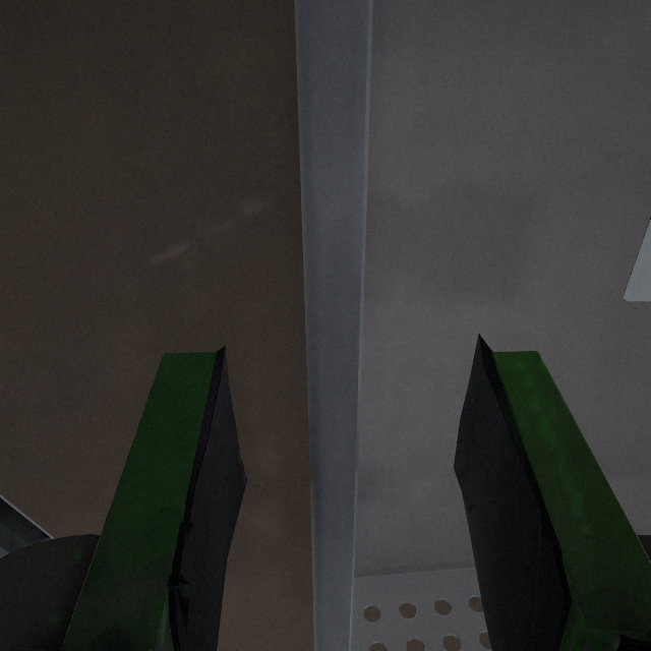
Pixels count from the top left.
Q1. What's the straight distance from point (63, 20) over to point (401, 427)? [cm] Round it. Don't use digits.
A1. thirteen centimetres

Q2. Find the depth of point (401, 427). [cm] Round it. Don't use digits.
A2. sixteen centimetres

Q3. Looking at this photo, what's the depth of point (63, 20)? [cm] Round it. Don't use digits.
A3. ten centimetres

Q4. Checking: how far is point (462, 519) from my camera right now? [cm] Round it. Don't use digits.
A4. nineteen centimetres

Q5. Along the viewing direction, how far away is point (570, 421)? [cm] Round it. Don't use digits.
A5. six centimetres

